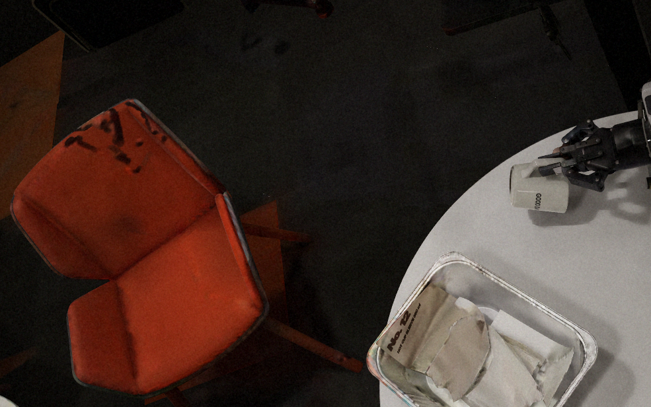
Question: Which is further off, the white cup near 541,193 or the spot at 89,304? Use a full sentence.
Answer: Measured from the camera, the farther of the white cup near 541,193 and the spot at 89,304 is the spot at 89,304.

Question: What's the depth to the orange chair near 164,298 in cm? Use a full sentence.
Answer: Along the camera's viewing axis, the orange chair near 164,298 is 216 centimetres out.

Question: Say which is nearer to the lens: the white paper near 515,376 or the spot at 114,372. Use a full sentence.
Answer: Looking at the white paper near 515,376 and the spot at 114,372, the camera sits closer to the white paper near 515,376.

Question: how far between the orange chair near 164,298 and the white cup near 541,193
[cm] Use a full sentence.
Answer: The orange chair near 164,298 and the white cup near 541,193 sit about 124 centimetres from each other.

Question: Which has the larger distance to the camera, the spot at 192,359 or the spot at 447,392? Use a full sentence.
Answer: Comparing how far the spot at 192,359 and the spot at 447,392 are from the camera, the farther is the spot at 192,359.

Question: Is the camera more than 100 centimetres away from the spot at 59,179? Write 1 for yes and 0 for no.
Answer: 1

